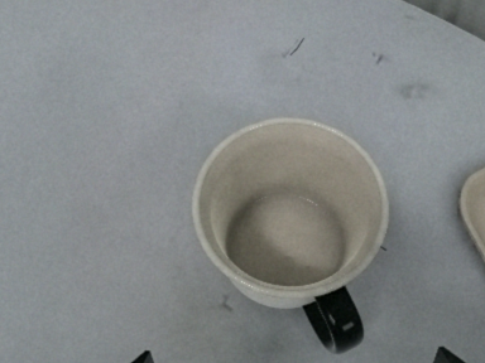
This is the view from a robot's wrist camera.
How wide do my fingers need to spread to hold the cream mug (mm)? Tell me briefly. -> The span of the cream mug from edge to edge is 79 mm.
